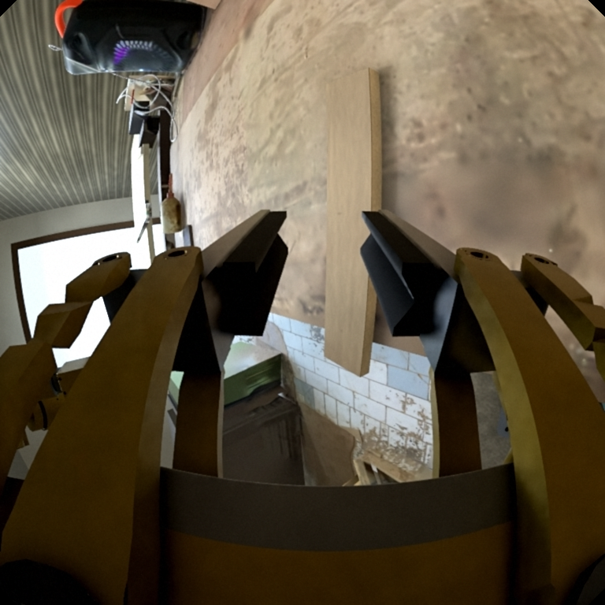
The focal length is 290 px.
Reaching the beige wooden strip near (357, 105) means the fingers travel 31 millimeters to the right, 87 millimeters up and 140 millimeters forward.
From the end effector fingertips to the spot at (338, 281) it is 154 millimeters.
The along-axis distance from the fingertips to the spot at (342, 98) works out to 156 millimeters.
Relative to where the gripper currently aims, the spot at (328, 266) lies 9 millimeters to the right and 71 millimeters down.
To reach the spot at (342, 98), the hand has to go right.
